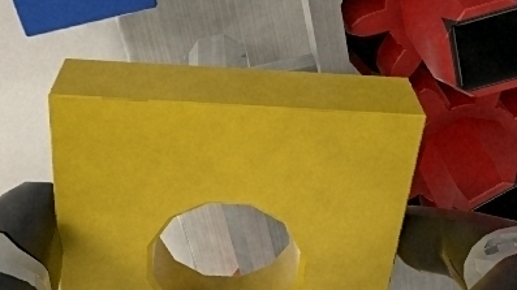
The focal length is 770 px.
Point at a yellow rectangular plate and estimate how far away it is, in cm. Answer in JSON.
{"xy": [164, 147], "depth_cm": 12.1}
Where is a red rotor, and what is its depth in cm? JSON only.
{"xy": [482, 59], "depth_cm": 15.9}
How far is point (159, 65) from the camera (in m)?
0.13
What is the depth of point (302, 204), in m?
0.13
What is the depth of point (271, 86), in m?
0.12
